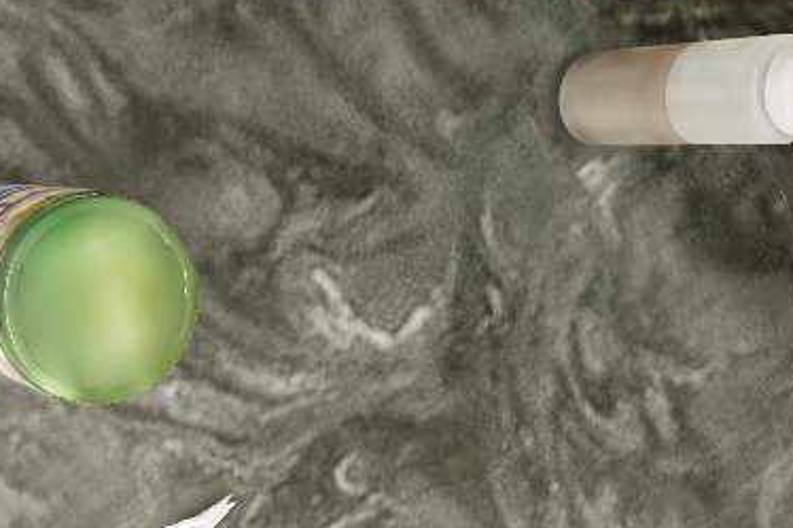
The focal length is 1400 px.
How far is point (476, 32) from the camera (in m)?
0.713
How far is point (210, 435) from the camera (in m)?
0.678
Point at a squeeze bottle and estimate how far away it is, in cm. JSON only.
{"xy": [673, 92], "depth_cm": 66.8}
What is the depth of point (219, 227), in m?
0.662
